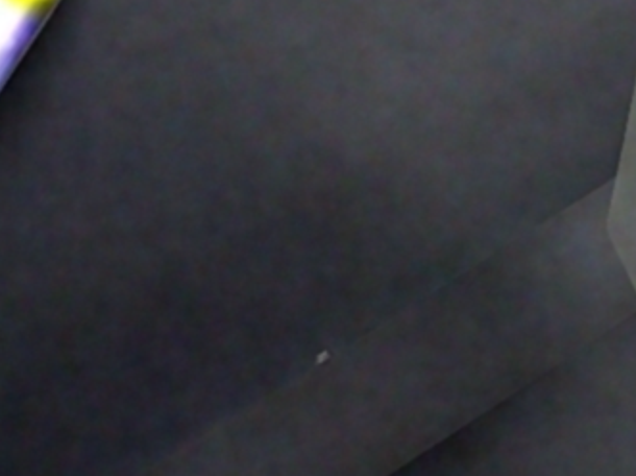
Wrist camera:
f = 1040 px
Point x=521, y=336 is at a depth of 12.6 centimetres.
Relative to the camera, point x=462, y=457 sits at a depth of 14.5 centimetres.
Relative to the camera, point x=148, y=375 sits at a depth of 14.5 centimetres.
The camera sees point x=225, y=329 at a depth of 14.7 centimetres.
Measured from the camera, point x=204, y=137 is 15.5 centimetres away.
